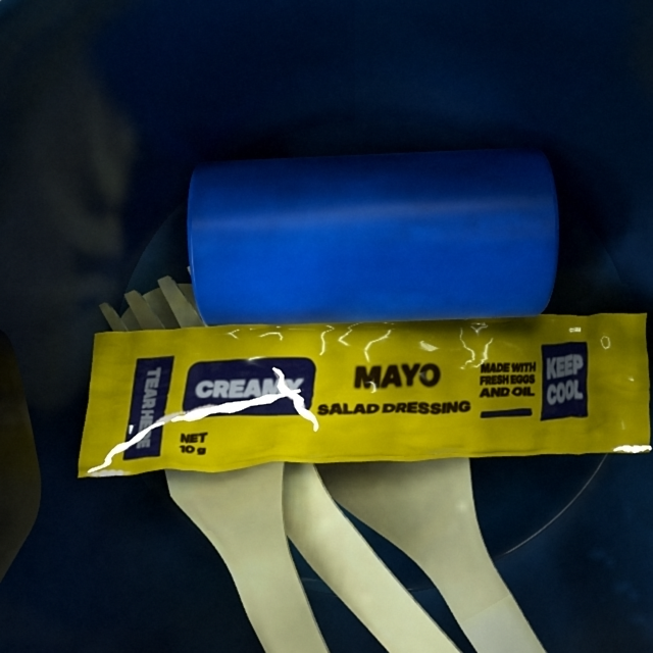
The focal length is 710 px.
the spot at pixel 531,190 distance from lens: 11.4 cm
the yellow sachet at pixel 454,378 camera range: 13.2 cm
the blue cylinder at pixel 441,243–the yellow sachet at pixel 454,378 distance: 2.9 cm
